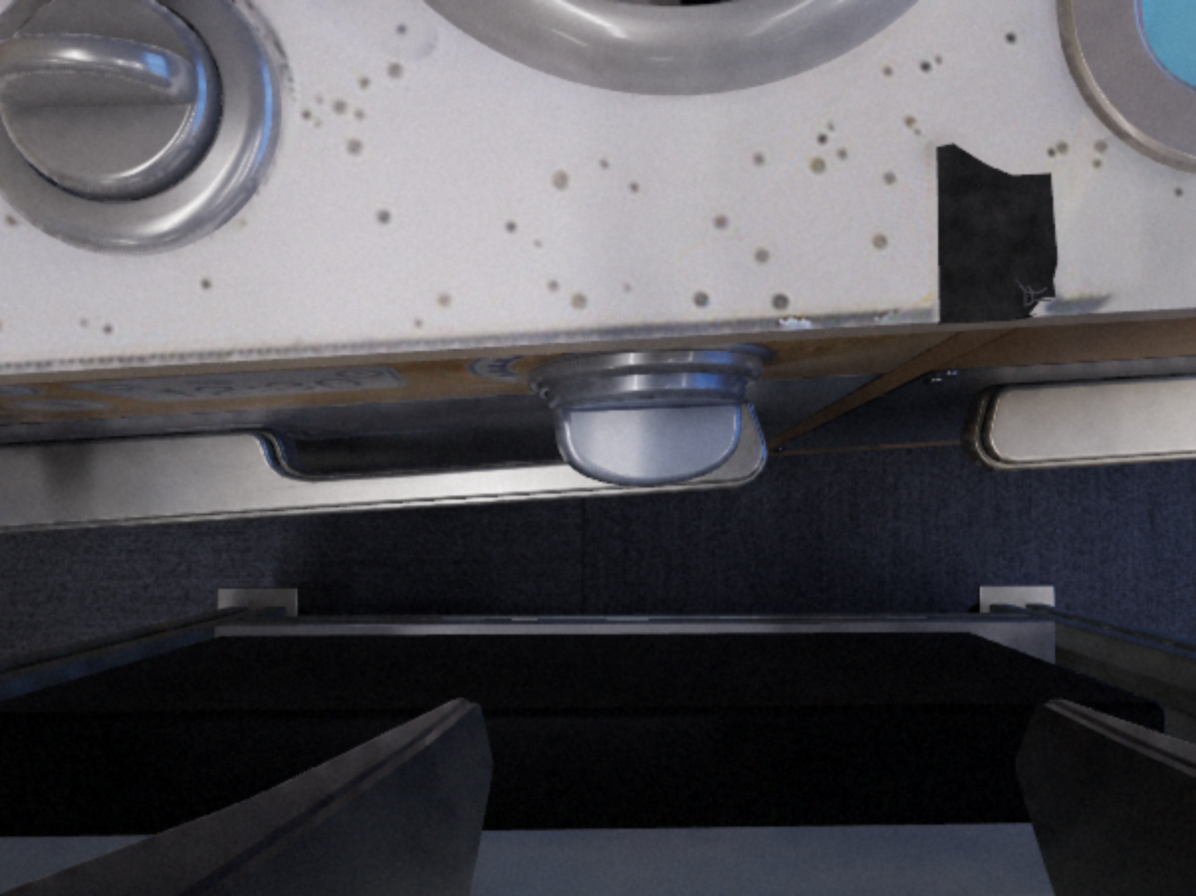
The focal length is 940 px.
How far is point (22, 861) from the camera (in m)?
0.175
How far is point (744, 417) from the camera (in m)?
0.317
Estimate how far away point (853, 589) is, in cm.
73.9
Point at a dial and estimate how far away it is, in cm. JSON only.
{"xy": [137, 86], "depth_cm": 15.7}
